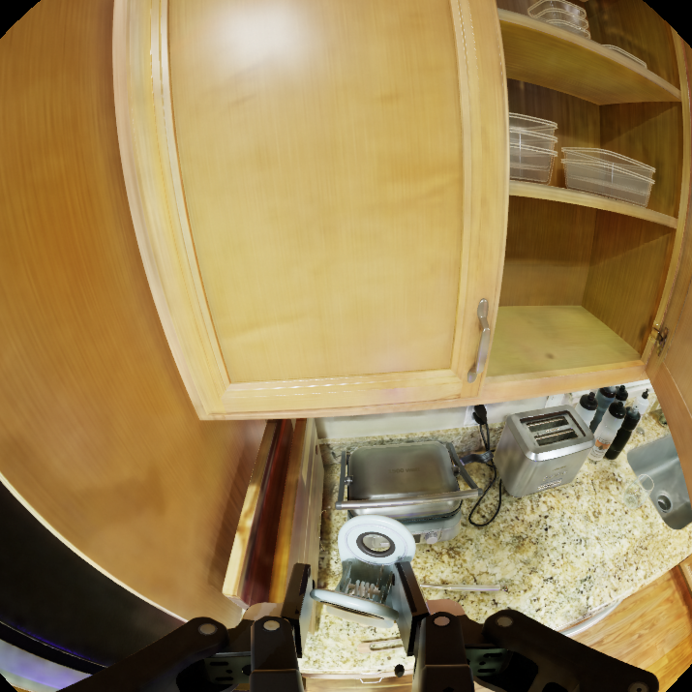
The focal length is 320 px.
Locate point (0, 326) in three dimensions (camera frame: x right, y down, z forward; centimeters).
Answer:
(-27.0, -1.8, 14.6)

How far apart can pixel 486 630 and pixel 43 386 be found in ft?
1.101

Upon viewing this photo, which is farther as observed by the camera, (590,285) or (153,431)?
(590,285)

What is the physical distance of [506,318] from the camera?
0.664 metres

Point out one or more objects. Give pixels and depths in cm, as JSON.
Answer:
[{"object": "silver toaster", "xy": [556, 437], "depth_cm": 77.8}]

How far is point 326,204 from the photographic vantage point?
323mm

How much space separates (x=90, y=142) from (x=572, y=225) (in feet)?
3.012

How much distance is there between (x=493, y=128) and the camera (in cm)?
26.7

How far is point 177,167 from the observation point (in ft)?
0.940

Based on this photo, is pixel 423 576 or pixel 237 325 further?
pixel 423 576

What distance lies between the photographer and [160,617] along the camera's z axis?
27.7 cm

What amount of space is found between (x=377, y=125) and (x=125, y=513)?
507 millimetres

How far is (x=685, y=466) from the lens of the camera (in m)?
0.254

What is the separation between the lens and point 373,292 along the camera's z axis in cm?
37.7

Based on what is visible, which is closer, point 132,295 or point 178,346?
point 132,295

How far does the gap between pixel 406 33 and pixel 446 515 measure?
88.6 cm

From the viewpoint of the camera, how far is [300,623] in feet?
0.238

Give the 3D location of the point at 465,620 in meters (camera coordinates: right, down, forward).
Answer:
(0.037, 0.085, 0.069)
